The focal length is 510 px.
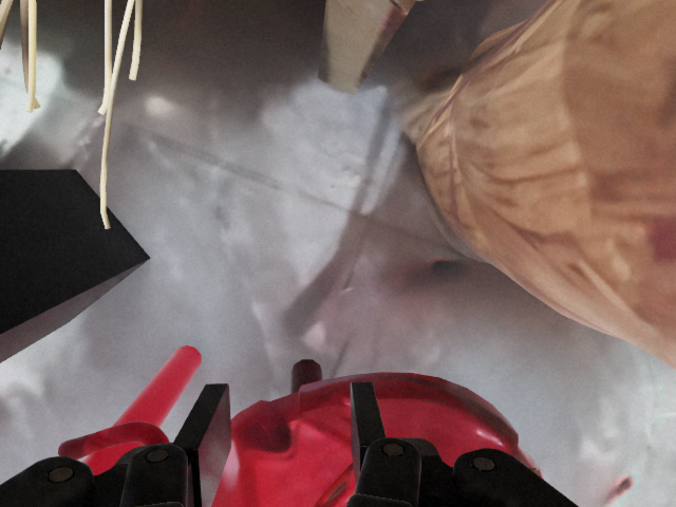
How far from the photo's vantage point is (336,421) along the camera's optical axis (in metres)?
0.465

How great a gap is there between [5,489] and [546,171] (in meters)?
0.251

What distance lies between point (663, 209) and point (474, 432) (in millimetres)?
343

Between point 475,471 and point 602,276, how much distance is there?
155mm

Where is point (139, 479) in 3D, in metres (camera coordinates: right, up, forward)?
(-0.039, -0.045, 0.100)

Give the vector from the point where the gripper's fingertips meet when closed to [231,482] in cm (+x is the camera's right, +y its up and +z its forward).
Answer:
(-8.4, -16.4, 31.4)

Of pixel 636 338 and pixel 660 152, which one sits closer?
pixel 660 152

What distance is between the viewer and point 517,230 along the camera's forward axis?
32.3 cm

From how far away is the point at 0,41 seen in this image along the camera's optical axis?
17.5cm

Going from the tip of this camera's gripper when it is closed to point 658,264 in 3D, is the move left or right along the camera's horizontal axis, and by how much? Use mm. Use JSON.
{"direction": "right", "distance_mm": 132}

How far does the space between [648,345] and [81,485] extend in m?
0.219

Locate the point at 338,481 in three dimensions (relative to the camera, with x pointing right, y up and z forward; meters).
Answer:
(0.000, -0.208, 0.464)

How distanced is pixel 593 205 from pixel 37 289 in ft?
1.243

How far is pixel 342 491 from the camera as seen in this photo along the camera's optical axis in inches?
18.18

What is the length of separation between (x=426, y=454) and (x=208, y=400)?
0.202ft

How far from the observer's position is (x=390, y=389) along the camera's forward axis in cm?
46.8

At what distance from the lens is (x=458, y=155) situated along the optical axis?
0.431m

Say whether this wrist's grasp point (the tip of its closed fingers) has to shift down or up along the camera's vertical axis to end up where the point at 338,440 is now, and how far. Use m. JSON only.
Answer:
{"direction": "down", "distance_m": 0.125}

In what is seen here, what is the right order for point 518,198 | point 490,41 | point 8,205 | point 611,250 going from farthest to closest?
point 490,41
point 8,205
point 518,198
point 611,250

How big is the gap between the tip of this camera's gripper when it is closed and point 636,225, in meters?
0.146

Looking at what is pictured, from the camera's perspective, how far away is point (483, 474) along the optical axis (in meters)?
0.101

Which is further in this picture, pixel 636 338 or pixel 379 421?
pixel 636 338

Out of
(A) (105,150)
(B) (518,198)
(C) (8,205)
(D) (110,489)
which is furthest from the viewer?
(C) (8,205)

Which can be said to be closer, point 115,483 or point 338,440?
point 115,483

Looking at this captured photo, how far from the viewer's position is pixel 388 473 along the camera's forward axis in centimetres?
10.1

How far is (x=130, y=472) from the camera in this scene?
0.102 meters

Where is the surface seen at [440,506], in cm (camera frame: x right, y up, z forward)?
(2.1, -5.2, 10.3)
